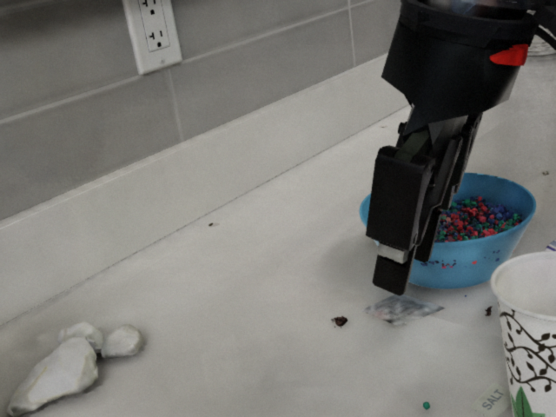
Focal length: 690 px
far object the surface at 363,252 vs the small white packet seen at 492,404: the surface at 363,252
viewer distance to the surface at 209,190: 93.2cm
farthest of the surface at 327,48 and the grey printed packet seen at 387,310: the surface at 327,48
distance between the surface at 431,19 and the surface at 327,48: 76.4cm
farther from camera (the surface at 377,349 vs the surface at 357,172): the surface at 357,172
the surface at 127,268 vs the surface at 431,19 farther: the surface at 127,268
